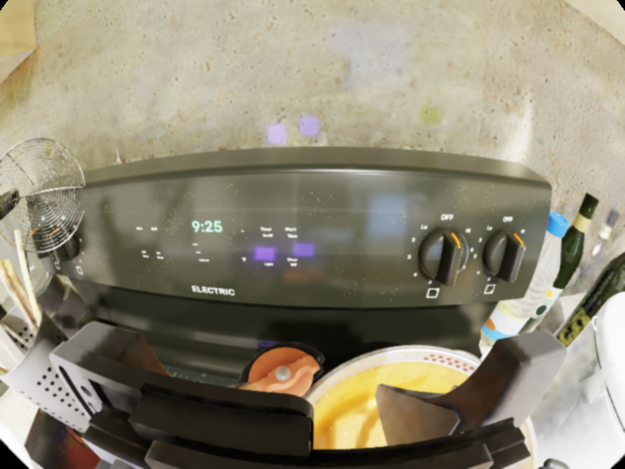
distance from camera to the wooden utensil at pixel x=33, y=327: 19.7 cm
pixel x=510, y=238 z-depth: 20.4 cm
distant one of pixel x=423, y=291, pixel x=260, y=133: pixel x=260, y=133
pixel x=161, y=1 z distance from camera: 19.9 cm
